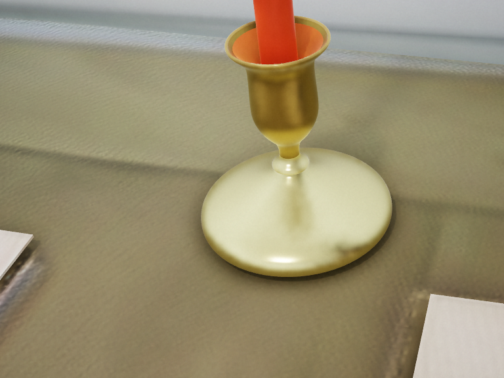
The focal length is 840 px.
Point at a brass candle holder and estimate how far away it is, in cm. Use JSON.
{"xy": [265, 193], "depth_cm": 30.0}
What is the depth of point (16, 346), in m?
0.28
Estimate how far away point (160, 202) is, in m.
0.34
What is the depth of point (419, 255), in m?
0.29
